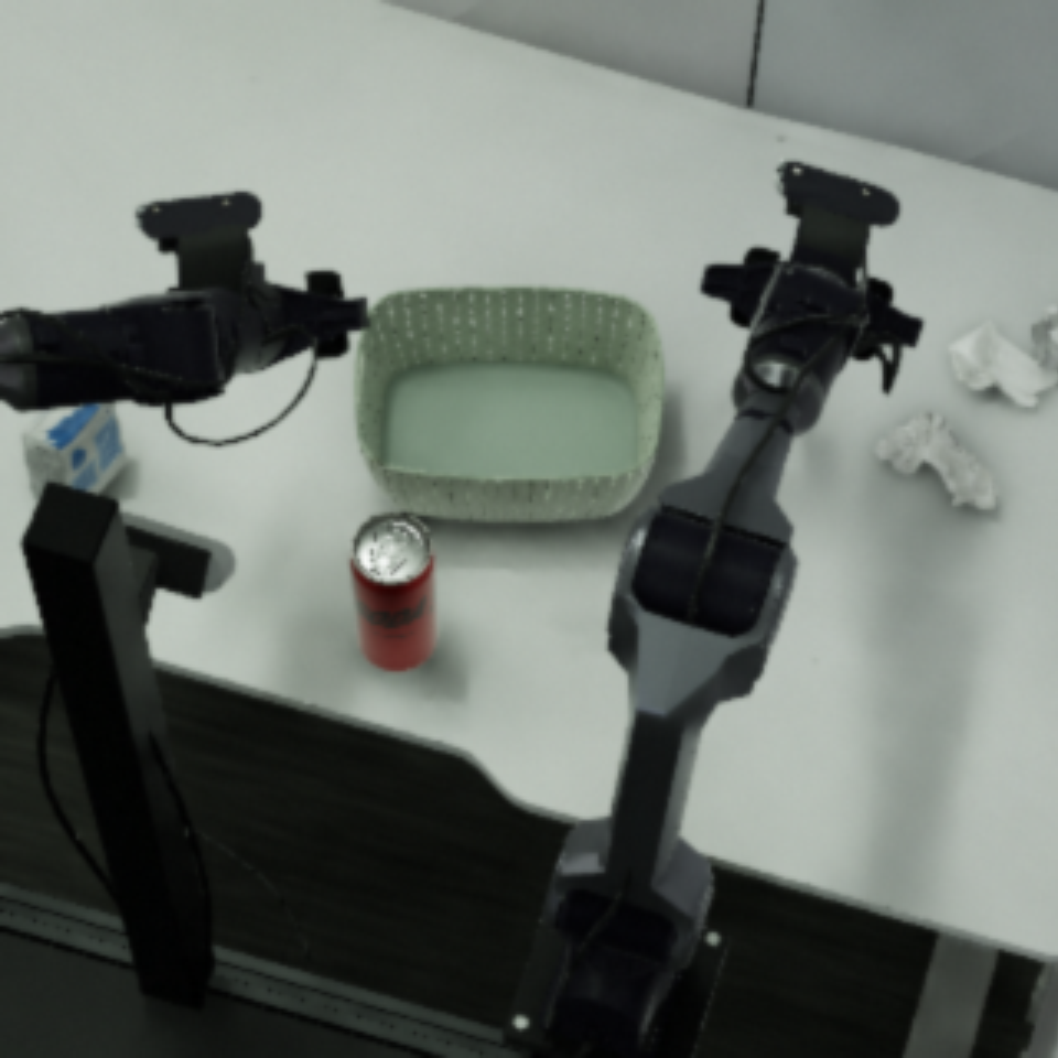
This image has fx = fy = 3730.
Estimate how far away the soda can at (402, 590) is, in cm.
248.7
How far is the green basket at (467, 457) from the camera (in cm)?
262.3
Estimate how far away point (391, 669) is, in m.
2.585
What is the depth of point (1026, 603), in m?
2.661
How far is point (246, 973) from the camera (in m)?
2.514
